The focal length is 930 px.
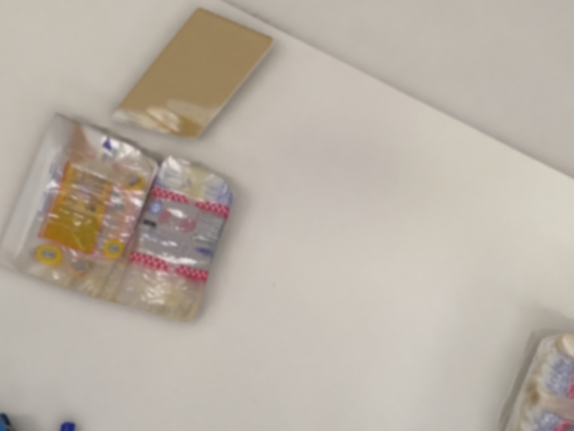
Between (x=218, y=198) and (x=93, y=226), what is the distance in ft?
0.608

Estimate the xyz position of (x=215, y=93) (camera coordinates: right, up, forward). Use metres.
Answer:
(-0.110, 0.186, 1.415)

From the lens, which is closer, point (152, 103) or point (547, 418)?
point (547, 418)

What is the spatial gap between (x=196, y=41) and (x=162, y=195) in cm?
24.7

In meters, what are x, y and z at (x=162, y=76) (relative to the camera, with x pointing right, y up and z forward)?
(-0.189, 0.211, 1.410)

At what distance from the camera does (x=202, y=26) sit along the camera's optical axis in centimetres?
143.3

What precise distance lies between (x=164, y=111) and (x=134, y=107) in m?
0.045

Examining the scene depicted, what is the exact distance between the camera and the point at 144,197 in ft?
4.476

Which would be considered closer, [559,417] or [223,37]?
[559,417]

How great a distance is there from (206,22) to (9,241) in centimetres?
44.3

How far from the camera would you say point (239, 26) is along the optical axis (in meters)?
1.441

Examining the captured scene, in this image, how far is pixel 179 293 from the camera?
1.354m

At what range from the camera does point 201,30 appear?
1431 millimetres

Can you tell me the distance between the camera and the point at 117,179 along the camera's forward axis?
1.360 meters

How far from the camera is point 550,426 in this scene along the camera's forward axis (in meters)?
1.298

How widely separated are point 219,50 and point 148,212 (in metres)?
0.275

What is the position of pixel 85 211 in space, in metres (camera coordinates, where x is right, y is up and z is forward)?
(-0.292, 0.006, 1.355)

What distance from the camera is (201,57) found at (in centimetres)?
142.1

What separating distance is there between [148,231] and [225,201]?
0.394 ft

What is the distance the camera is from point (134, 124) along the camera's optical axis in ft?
4.644

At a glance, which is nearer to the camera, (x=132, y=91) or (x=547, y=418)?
(x=547, y=418)
